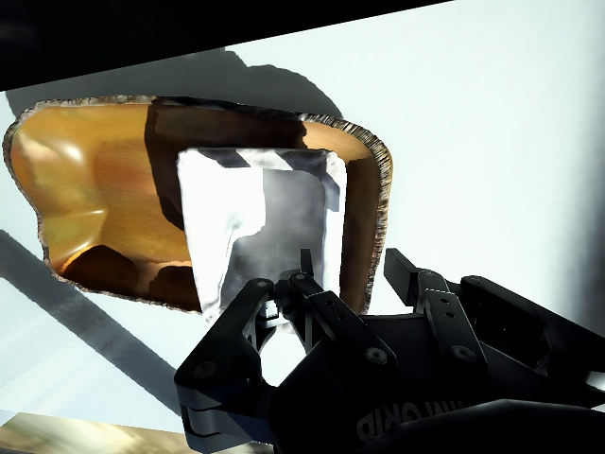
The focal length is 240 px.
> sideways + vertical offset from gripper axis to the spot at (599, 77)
25 cm to the right / 14 cm up.
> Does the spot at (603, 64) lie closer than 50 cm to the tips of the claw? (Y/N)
Y.
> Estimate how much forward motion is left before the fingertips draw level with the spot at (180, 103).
~12 cm.
